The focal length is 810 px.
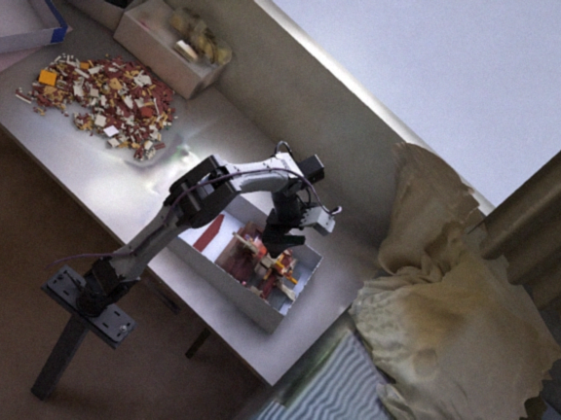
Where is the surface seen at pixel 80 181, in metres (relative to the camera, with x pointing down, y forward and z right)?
(-0.069, 1.976, -0.482)

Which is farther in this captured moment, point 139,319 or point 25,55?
point 139,319

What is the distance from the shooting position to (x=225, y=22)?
2.265 m

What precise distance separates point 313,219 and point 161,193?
1.423 feet

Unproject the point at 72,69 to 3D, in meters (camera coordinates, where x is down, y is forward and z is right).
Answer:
(-0.366, 2.136, -0.541)

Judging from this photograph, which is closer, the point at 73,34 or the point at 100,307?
the point at 100,307

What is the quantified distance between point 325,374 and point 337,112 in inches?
27.63

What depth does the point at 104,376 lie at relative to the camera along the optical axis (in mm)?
2243

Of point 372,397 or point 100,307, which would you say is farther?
point 372,397

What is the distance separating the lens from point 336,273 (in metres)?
2.167

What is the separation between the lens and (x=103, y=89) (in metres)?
2.144

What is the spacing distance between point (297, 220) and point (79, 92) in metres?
0.682

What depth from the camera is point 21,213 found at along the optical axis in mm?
2417

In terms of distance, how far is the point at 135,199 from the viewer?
2.017 meters

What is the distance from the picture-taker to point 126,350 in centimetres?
231.5

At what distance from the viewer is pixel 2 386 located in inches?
83.06

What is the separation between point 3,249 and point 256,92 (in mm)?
843
